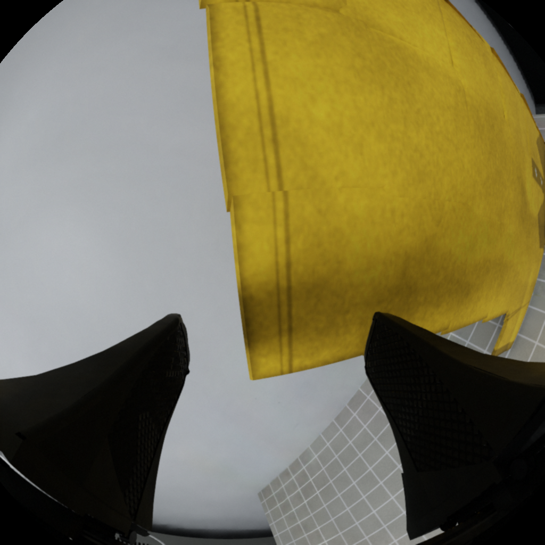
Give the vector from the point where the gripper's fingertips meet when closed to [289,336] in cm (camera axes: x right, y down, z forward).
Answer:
(0.3, 0.3, 1.3)

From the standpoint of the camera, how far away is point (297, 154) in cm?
7.3

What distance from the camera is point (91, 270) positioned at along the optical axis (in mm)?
246

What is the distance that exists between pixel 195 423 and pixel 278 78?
460 millimetres

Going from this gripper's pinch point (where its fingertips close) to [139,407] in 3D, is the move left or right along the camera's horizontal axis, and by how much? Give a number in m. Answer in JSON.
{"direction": "left", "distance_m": 0.036}

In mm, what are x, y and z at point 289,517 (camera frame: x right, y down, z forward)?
(40, 584, 346)

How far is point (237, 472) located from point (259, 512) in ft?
1.220

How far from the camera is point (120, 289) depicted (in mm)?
264

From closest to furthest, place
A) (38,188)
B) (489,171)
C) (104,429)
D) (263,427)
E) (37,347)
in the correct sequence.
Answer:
1. (104,429)
2. (489,171)
3. (38,188)
4. (37,347)
5. (263,427)

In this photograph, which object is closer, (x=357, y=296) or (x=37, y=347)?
(x=357, y=296)

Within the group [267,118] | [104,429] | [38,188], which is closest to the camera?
[104,429]

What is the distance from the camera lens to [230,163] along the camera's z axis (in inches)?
2.75

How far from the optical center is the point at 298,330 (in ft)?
0.314

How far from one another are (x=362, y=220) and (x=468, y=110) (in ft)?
0.351

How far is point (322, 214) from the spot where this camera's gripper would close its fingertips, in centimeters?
4.6

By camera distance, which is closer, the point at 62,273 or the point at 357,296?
the point at 357,296

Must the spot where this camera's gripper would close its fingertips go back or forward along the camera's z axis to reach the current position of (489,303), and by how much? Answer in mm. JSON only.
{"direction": "forward", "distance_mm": 52}

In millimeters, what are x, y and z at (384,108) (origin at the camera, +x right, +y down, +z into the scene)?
(46, -67, 73)

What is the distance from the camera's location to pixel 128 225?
0.250 meters

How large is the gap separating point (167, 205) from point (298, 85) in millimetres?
237

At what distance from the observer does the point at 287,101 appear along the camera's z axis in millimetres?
66

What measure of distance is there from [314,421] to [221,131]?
1.700 feet

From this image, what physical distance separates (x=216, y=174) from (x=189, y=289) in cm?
14.8

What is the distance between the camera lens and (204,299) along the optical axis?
300mm

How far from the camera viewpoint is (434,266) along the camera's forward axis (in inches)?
4.06

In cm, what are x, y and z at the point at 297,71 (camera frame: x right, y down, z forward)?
(0.9, -7.2, 6.3)
